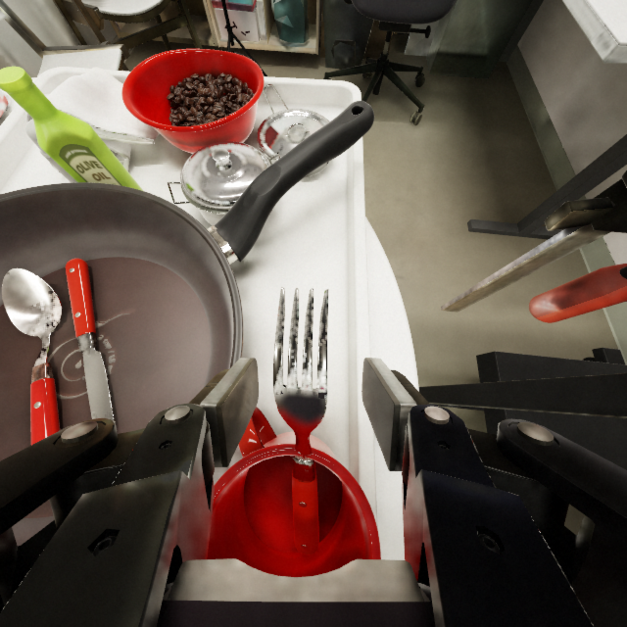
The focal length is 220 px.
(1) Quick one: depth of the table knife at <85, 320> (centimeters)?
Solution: 20.5 cm.
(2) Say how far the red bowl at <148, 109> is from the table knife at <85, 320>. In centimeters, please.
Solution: My estimate is 27.2 cm.
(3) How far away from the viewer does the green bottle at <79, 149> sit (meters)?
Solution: Maybe 0.198 m.
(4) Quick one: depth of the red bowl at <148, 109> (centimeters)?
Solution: It's about 27.9 cm away.
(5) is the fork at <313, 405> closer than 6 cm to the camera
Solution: No.
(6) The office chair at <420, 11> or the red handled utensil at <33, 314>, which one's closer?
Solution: The red handled utensil is nearer the lens.
